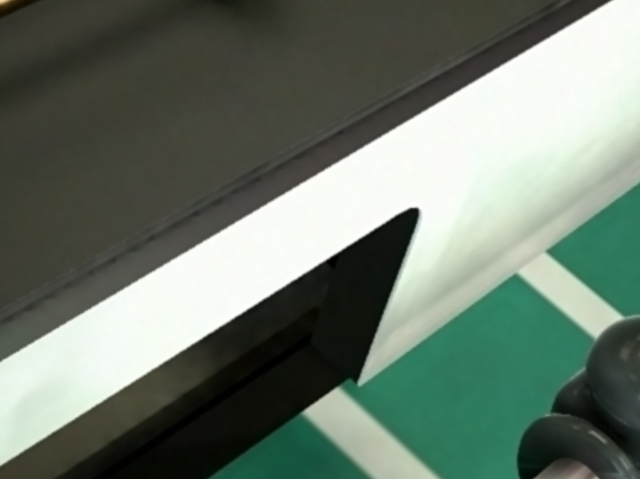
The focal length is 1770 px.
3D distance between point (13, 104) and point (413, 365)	165 mm.
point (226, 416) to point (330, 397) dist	29 mm.
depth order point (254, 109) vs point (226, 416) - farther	Point (226, 416).
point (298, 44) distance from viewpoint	392 mm.
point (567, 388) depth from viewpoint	375 mm.
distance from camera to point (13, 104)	361 mm.
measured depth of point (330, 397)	473 mm.
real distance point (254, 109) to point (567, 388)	89 mm.
